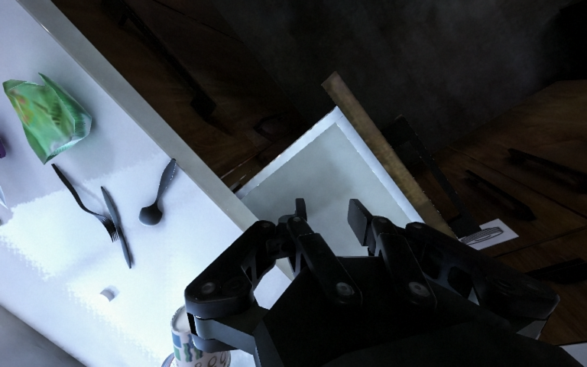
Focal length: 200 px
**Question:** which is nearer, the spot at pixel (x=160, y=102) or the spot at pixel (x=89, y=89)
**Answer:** spot at pixel (x=89, y=89)

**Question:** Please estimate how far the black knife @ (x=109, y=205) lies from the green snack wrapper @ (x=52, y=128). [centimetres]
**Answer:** 12.0

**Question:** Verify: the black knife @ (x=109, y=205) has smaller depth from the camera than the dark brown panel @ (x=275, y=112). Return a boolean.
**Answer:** true

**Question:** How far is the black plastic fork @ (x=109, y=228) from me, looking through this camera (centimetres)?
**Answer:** 32.4

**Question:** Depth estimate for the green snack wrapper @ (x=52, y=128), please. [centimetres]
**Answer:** 23.0

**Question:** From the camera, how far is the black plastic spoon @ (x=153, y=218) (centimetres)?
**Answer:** 27.6

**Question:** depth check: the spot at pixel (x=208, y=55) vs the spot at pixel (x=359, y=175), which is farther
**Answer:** spot at pixel (x=208, y=55)

